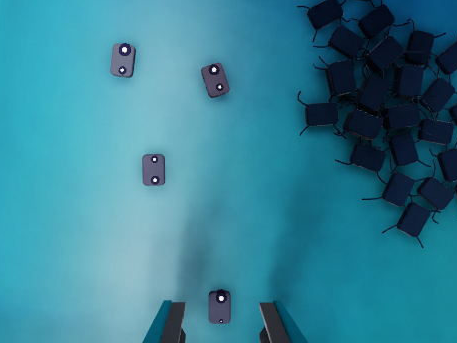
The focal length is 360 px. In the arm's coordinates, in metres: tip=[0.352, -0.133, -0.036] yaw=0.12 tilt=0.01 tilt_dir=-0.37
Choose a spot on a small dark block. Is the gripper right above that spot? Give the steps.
Small dark block: pixel (218, 317)
Going straight down, the gripper lands at: (221, 308)
Offset right in the image ≈ -0.002 m
Offset up in the image ≈ -0.006 m
Image right, in the arm's axes = (cos(yaw), sin(yaw)) = (cos(0.12), sin(0.12)) = (0.993, 0.120)
Image up, in the arm's axes = (-sin(yaw), cos(yaw)) = (-0.120, 0.993)
Move = offset right × image right + offset up × image up = -0.002 × (0.993, 0.120) + (-0.006) × (-0.120, 0.993) = (-0.001, -0.006) m
New position = tip + move = (0.352, -0.133) + (-0.001, -0.006) = (0.351, -0.139) m
Length of the move = √((-0.001)² + (-0.006)²) = 0.006 m
Lined up (within 0.02 m)? 0.006 < 0.02, so yes
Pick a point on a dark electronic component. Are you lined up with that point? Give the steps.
Dark electronic component: pixel (403, 187)
Going straight down, the gripper lands at: (221, 308)
Offset right in the image ≈ 0.107 m
Offset up in the image ≈ 0.071 m
Image right, in the arm's axes = (cos(yaw), sin(yaw)) = (cos(0.12), sin(0.12)) = (0.993, 0.120)
Image up, in the arm's axes = (-sin(yaw), cos(yaw)) = (-0.120, 0.993)
Move = offset right × image right + offset up × image up = 0.107 × (0.993, 0.120) + 0.071 × (-0.120, 0.993) = (0.098, 0.083) m
New position = tip + move = (0.352, -0.133) + (0.098, 0.083) = (0.450, -0.050) m
Length of the move = √(0.098² + 0.083²) = 0.128 m
Lined up (within 0.02 m)? 0.128 ≥ 0.02, so no
